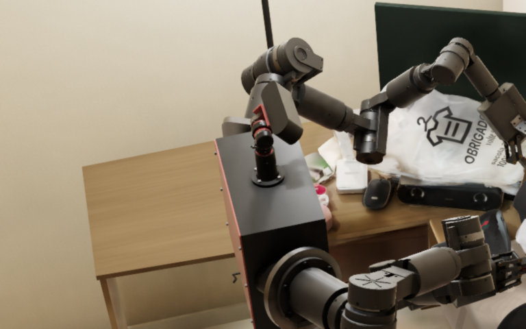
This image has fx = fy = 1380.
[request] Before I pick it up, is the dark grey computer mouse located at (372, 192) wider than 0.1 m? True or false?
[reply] False
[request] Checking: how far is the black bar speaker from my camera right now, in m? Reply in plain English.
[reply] About 3.36 m from the camera.
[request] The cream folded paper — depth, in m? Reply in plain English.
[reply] Estimated at 3.60 m.
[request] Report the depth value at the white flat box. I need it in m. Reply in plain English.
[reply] I'd estimate 3.53 m.
